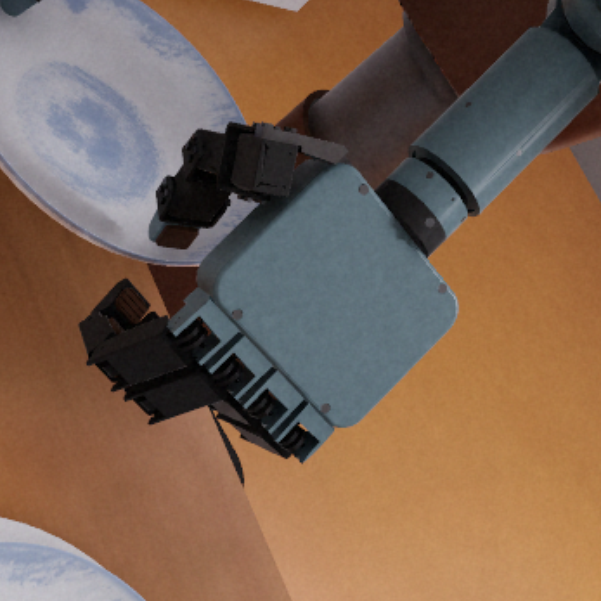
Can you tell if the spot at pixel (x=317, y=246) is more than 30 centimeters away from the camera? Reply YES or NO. YES
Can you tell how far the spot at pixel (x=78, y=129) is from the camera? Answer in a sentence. I'd estimate 58.3 centimeters.
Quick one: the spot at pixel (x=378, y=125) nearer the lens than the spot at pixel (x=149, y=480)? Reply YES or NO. NO
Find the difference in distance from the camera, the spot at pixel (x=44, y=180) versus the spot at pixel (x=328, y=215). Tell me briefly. 7.4 centimeters behind.
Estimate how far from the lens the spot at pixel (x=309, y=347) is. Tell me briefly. Looks like 47.9 centimeters.
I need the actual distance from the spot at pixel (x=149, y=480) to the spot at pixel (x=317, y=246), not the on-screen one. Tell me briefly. Looks like 24.2 centimeters.
